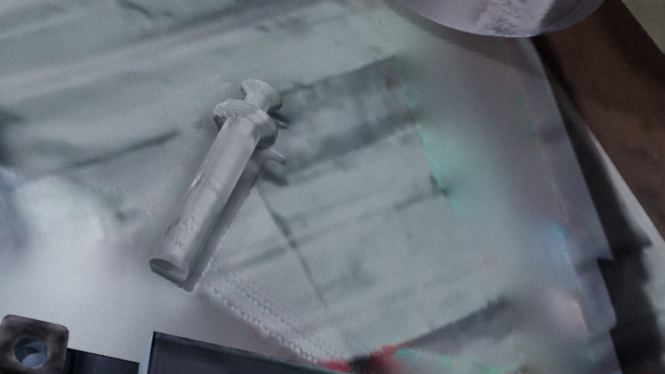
Query: Which of these is closer to the viewer: the syringe at pixel (x=232, y=154) or pixel (x=95, y=360)?
Result: Pixel (x=95, y=360)
Query: does the camera sit more than 18 centimetres from pixel (x=236, y=365)
Result: Yes
Query: Between pixel (x=645, y=31) and pixel (x=82, y=364), what's closest to the camera?
Result: Pixel (x=82, y=364)
Query: Give me the range from the camera to pixel (x=645, y=12). (Unit: cm) Roughly is fine.
Result: Roughly 55 centimetres
Query: Tell me the distance from the viewpoint to pixel (x=250, y=122). (Unit: cm) Roughly is fine.
Result: Roughly 48 centimetres
Query: Estimate how far the syringe at pixel (x=232, y=154) lies from pixel (x=250, y=122) in the physical scene. (Unit: cm) Roughly is fine.
Result: Roughly 1 centimetre
Query: depth from camera for pixel (x=661, y=26)
(Unit: cm) Roughly is fine.
Result: Roughly 55 centimetres
